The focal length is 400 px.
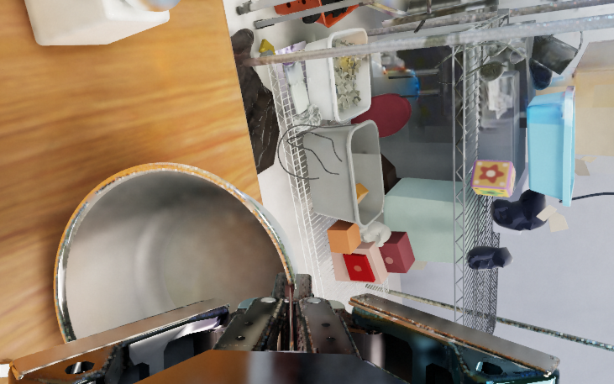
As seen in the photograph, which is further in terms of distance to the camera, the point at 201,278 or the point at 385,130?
the point at 385,130

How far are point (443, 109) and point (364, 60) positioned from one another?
1.125ft

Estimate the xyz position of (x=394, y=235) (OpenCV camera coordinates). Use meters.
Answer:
(0.337, 0.169, 1.556)

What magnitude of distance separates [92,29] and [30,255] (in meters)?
0.11

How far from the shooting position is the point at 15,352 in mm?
185

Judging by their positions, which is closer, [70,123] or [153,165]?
[153,165]

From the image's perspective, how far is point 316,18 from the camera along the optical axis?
49.36 inches

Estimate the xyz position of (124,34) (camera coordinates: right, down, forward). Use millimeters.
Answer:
(-84, -73, 185)

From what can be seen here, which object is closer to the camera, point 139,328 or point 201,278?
point 139,328

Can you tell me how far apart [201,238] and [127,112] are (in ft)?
0.26

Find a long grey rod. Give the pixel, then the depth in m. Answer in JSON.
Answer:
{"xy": [270, 22], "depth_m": 1.292}

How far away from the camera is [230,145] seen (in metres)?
0.28

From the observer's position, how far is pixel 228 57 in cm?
27.5

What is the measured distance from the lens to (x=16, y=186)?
180 millimetres

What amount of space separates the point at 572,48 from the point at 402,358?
1187 millimetres

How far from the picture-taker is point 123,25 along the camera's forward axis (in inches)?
6.46

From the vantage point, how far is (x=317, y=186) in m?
1.43

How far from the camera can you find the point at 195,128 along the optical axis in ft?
0.85
